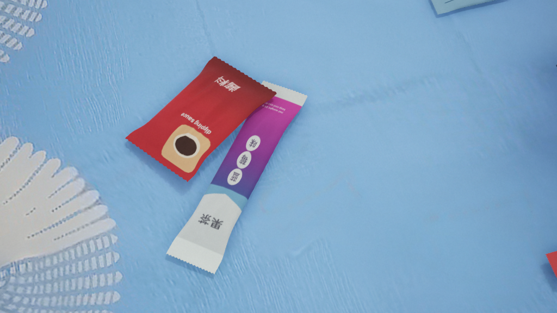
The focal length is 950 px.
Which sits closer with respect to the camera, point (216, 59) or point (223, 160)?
point (223, 160)

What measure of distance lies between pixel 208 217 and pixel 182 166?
4.6cm

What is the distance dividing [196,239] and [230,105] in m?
0.109

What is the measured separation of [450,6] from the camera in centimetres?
76.8

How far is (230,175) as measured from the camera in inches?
27.06

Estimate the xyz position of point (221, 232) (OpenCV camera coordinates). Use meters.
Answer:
(-0.040, 0.053, 0.666)

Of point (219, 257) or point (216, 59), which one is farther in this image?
point (216, 59)

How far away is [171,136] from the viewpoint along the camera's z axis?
702 millimetres

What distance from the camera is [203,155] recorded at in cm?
69.1

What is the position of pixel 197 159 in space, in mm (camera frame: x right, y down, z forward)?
(-59, 2, 690)

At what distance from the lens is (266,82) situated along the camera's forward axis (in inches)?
28.92

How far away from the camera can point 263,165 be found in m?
0.694

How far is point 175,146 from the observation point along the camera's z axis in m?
0.698

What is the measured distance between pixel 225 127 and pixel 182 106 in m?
0.040

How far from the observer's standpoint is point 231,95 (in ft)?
2.352

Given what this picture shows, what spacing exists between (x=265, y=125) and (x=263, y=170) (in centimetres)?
3.6

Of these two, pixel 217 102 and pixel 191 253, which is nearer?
pixel 191 253

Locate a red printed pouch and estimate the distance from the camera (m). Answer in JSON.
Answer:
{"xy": [174, 127], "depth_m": 0.705}
